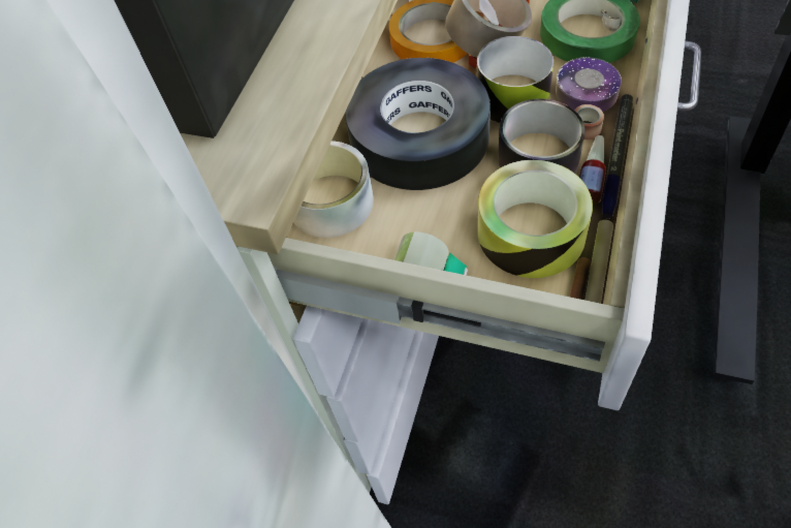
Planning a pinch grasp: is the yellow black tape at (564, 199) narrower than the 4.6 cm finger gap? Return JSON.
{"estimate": false}
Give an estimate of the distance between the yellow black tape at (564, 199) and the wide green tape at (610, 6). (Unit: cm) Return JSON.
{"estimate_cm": 32.0}
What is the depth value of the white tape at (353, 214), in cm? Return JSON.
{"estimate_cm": 71.6}
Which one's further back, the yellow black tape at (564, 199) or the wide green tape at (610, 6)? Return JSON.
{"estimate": "wide green tape"}
